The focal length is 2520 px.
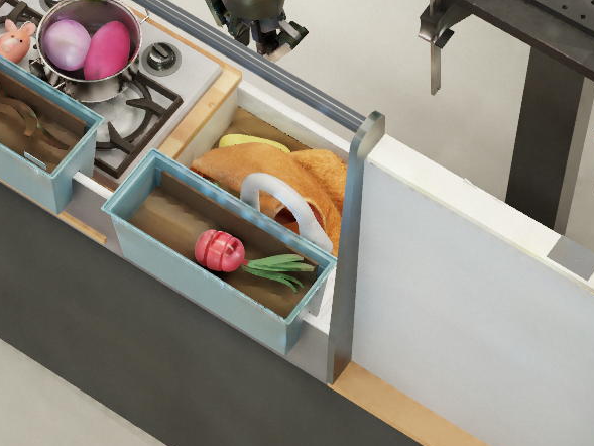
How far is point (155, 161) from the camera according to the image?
114.62 inches

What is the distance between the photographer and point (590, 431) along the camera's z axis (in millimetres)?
2717

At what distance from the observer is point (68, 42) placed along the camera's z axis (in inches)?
120.74

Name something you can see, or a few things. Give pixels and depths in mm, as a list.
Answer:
- faucet [307,230]: 2843 mm
- red toy [208,252]: 2849 mm
- purple toy [67,52]: 3067 mm
- stove knob [155,57]: 3132 mm

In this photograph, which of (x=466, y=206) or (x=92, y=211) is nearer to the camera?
(x=466, y=206)

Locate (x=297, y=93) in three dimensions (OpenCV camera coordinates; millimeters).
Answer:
(0, -131, 2551)

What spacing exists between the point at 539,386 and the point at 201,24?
21.09 inches

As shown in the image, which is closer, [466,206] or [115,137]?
[466,206]

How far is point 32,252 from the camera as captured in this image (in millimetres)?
3228

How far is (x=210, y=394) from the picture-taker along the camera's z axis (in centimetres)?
322.8

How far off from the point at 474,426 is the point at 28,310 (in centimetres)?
76.7

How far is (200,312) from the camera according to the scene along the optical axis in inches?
120.00

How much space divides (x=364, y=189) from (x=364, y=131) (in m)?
0.110

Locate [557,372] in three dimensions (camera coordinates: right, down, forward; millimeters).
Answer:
(274, 158, 2654)

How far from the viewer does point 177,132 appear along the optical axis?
122.55 inches

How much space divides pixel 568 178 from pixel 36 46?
0.774m

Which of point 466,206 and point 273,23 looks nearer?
point 466,206

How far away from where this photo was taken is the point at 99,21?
3.135 meters
